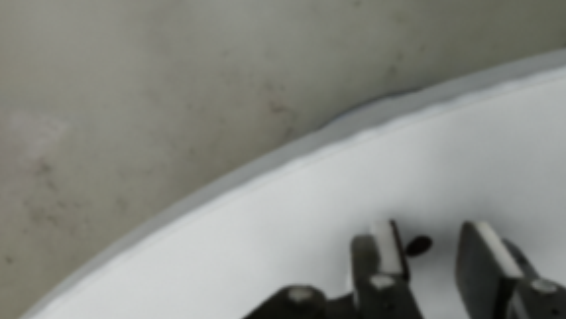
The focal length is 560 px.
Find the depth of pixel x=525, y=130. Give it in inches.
6.3 inches
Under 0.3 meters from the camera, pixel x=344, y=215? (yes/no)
yes
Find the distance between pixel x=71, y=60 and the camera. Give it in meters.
0.917 meters
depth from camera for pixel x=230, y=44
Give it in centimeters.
89.3 centimeters
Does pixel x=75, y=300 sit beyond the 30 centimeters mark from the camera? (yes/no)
no
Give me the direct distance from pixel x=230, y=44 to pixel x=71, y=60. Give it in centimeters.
25.1 centimeters
